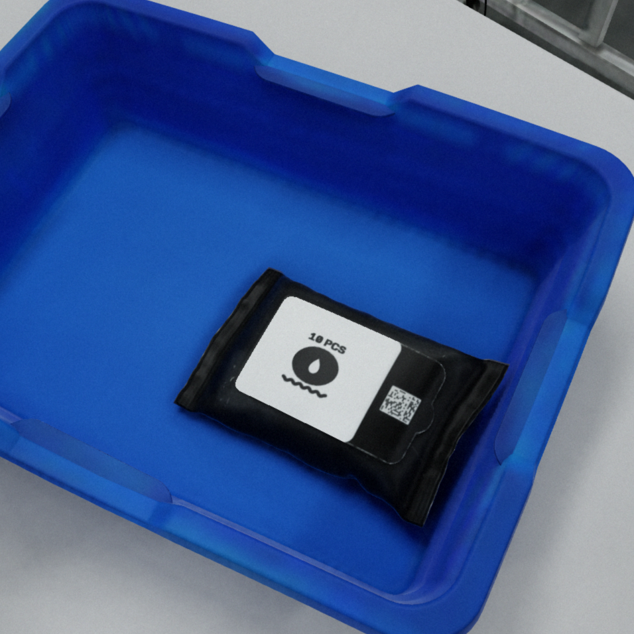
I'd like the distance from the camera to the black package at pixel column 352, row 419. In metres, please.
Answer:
0.364
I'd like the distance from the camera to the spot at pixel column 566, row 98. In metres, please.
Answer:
0.493
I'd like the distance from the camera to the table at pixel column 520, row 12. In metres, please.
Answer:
1.461
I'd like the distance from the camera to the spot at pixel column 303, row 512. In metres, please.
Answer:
0.375
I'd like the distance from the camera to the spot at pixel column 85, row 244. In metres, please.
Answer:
0.450
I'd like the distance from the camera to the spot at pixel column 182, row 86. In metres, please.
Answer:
0.449
